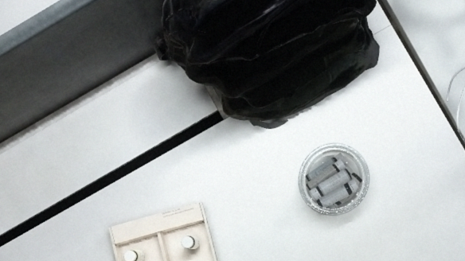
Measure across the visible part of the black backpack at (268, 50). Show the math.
Actual span ≈ 40.9 cm
Edge pixels: (155, 50), (379, 50)
Span in the image = 379 - 155 = 224 px
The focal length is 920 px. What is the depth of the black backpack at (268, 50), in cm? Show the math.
Distance = focal length · actual span / span in the image = 920 · 40.9 / 224 = 168.0 cm
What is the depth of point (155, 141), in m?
1.743
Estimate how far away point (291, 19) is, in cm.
134.9
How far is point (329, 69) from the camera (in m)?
1.654
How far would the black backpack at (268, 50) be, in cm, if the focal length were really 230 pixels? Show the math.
Distance = focal length · actual span / span in the image = 230 · 40.9 / 224 = 42.0 cm
